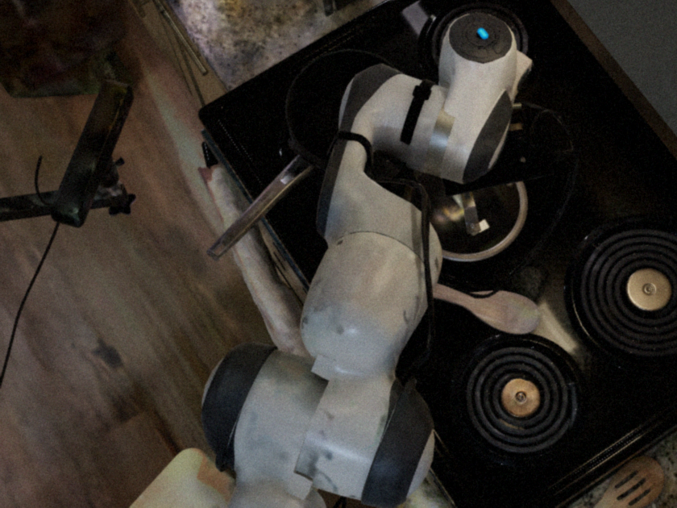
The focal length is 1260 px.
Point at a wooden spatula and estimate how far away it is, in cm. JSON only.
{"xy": [652, 484], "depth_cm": 171.8}
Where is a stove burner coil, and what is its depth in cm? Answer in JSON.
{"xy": [524, 402], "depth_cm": 170.2}
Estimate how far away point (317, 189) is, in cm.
184.6
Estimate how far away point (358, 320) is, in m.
1.111
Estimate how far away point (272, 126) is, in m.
1.860
